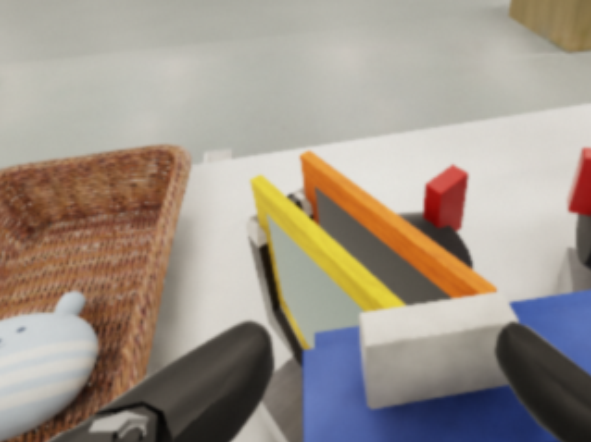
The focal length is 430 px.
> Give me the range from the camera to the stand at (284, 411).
30.1 cm.
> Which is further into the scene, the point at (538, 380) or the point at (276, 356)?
The point at (276, 356).
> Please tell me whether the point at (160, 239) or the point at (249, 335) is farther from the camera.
The point at (160, 239).
